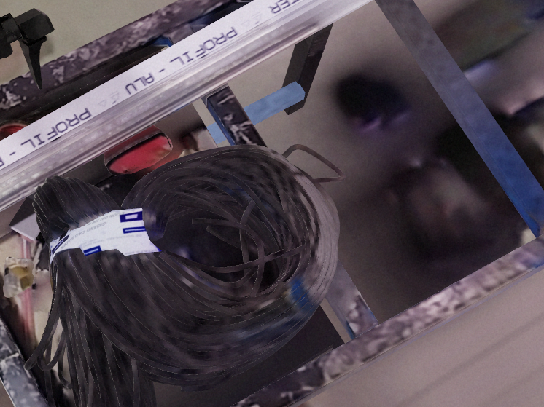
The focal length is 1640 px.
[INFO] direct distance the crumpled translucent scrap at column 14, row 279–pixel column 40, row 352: 0.23m.
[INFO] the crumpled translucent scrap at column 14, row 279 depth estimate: 2.52m.
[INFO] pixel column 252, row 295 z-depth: 2.42m.
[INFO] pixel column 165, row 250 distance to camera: 2.38m.
